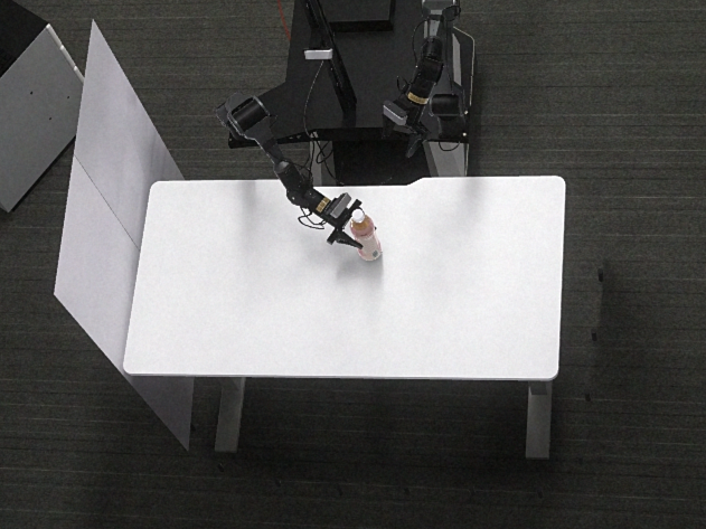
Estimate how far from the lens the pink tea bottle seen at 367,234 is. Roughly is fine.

The pink tea bottle seen at 367,234 is at a depth of 4.5 metres.

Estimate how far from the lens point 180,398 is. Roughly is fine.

Point 180,398 is at a depth of 5.2 metres.

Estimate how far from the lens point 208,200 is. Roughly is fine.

Point 208,200 is at a depth of 4.8 metres.

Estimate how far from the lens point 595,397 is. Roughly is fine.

Point 595,397 is at a depth of 5.1 metres.

